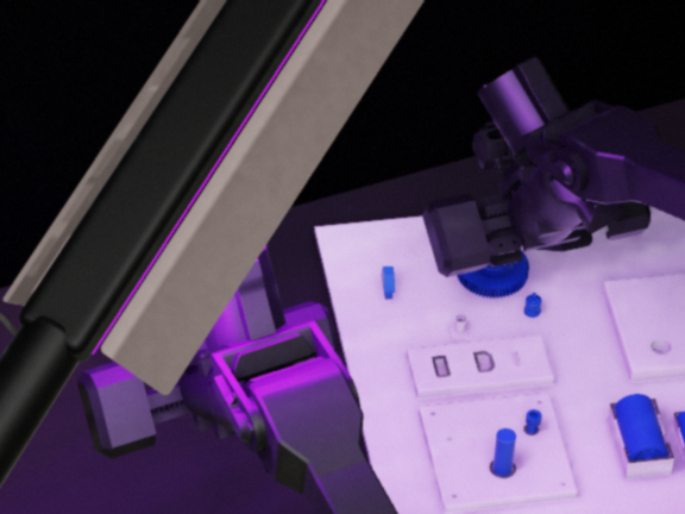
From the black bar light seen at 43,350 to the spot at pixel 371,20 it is 0.31 meters.
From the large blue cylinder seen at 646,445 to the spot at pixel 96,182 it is 0.74 meters.
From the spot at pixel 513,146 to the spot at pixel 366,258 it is 0.25 meters.
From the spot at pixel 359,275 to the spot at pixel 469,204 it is 0.16 meters.
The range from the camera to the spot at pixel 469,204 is 2.95 meters.
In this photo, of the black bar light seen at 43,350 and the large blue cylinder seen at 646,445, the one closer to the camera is the black bar light.
